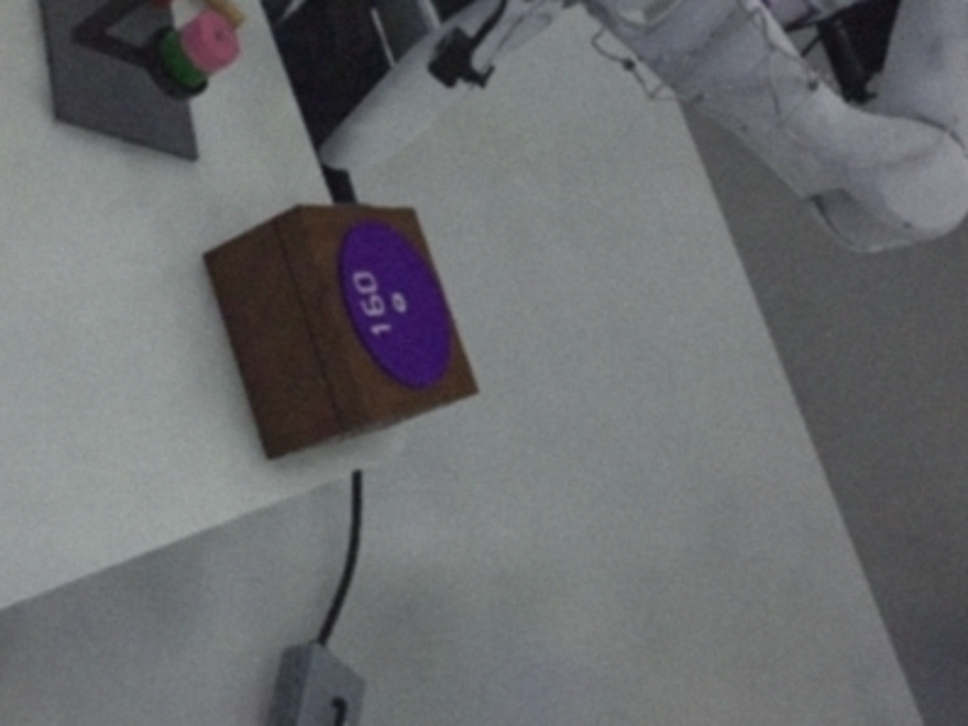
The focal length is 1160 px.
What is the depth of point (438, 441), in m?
2.45
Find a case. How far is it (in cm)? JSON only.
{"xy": [321, 375], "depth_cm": 85.6}
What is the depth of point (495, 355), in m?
2.81
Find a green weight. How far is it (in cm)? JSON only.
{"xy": [187, 67], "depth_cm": 83.8}
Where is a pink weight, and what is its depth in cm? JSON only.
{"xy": [201, 47], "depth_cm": 82.6}
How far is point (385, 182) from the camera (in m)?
2.68
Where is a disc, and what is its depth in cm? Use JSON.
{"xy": [394, 275], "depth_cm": 93.0}
